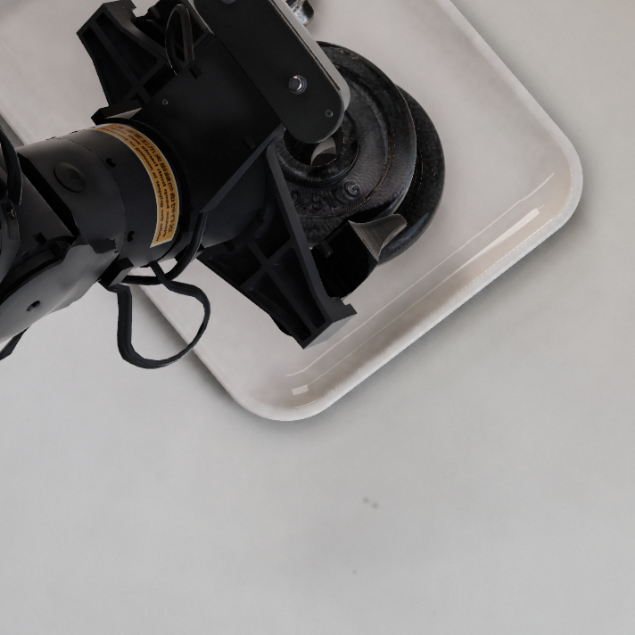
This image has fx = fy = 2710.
### Straight-line distance, pixel column 408, row 37 to pixel column 169, row 207 in inches?
9.8

### How far apart, point to point, are pixel column 52, row 300 and pixel column 423, row 624 in inches?
10.8

### depth from camera for pixel column 471, row 45
(Unit: inches)
48.9

### need distance pixel column 63, row 453 to pixel column 471, row 45
(Unit: inches)
10.4

### Could you estimate how far pixel column 63, row 453 is from the camera in inches?
46.9

### Quick one: pixel column 52, row 300 or pixel column 423, row 624, which is farther out from the camera?
pixel column 423, row 624

### Which one is farther, camera-wise: pixel column 169, row 207 or pixel column 408, row 37?
pixel column 408, row 37

